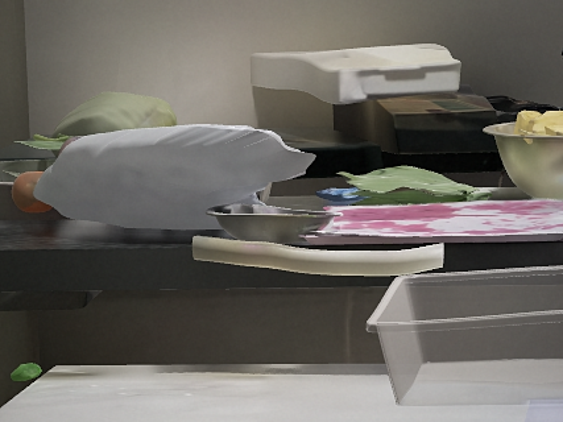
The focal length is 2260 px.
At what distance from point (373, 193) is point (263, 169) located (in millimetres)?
421

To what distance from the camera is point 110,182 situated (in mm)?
3443

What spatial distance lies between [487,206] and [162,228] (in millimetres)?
502

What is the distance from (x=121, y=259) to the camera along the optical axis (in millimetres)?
3294

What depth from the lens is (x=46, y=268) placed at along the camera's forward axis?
331.1 centimetres

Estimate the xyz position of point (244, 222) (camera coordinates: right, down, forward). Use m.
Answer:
(-0.053, 0.016, 3.236)

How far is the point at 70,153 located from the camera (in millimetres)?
3437

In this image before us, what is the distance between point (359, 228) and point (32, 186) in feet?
2.017

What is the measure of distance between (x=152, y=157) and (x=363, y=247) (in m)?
0.345

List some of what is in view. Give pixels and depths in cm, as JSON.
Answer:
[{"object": "white carrier bag", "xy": [158, 158], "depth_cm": 331.8}, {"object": "collard leaf", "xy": [383, 178], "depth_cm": 364.6}, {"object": "translucent plastic tub", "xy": [533, 314], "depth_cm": 286.1}, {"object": "steel bowl", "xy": [529, 172], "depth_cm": 362.2}, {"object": "pink stained white square", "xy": [476, 223], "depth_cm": 330.5}]

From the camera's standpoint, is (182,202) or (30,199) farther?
(30,199)

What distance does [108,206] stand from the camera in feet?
11.512

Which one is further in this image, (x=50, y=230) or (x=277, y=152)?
(x=50, y=230)

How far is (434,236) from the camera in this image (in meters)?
3.205

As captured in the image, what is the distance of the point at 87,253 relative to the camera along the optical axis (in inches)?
129.92

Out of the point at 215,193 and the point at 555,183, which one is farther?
the point at 555,183

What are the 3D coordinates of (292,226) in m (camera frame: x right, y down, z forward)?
(0.015, 0.022, 3.232)

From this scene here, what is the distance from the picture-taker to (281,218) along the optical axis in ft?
10.573
